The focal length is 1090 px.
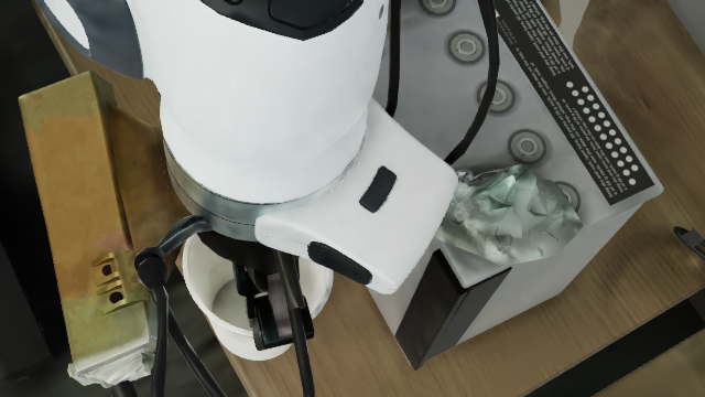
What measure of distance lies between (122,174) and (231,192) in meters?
0.076

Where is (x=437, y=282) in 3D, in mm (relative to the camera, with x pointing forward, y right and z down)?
(625, 49, 48)

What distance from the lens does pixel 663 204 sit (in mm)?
860

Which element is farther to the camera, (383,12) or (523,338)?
(523,338)

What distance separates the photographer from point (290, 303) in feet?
1.614

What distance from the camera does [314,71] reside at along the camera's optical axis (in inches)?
14.00

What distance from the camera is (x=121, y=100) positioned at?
0.847 meters

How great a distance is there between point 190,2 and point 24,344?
3.380ft

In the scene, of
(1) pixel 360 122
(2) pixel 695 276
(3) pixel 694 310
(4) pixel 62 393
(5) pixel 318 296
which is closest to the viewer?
(1) pixel 360 122

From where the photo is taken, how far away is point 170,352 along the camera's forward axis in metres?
1.382

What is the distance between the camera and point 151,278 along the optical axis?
409 millimetres

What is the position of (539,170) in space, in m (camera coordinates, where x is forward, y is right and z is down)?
(0.628, 0.108, -0.016)

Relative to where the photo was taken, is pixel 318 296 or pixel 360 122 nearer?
pixel 360 122

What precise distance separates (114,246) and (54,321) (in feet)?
3.138

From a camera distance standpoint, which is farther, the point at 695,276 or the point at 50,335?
the point at 50,335

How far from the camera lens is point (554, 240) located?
60.6 cm

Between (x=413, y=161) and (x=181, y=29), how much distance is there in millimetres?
158

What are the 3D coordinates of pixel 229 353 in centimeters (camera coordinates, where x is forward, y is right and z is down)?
(78.1, -8.8, 11.1)

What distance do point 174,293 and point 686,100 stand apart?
2.461ft

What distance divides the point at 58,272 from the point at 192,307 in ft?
3.086

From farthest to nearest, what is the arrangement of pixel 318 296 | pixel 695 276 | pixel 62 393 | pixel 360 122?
pixel 62 393, pixel 695 276, pixel 318 296, pixel 360 122

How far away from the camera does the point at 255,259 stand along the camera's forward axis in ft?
1.730

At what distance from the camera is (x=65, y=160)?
49.4 cm
